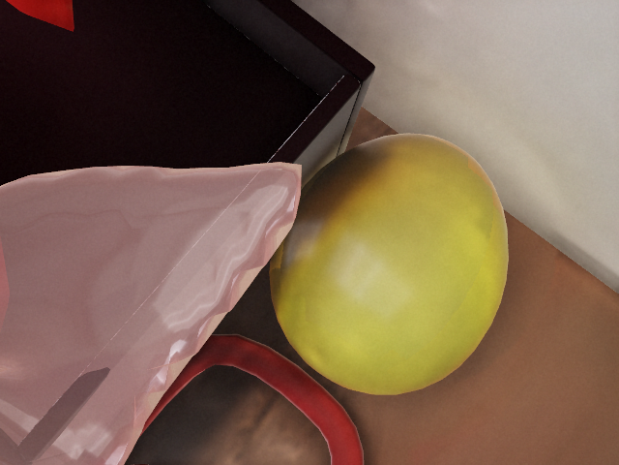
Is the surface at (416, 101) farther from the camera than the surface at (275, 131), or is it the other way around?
The surface at (416, 101) is the farther one.
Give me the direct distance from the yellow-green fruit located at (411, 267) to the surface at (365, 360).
Somewhere around 0.025 m.
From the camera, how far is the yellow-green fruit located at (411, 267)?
Looks like 0.208 m.
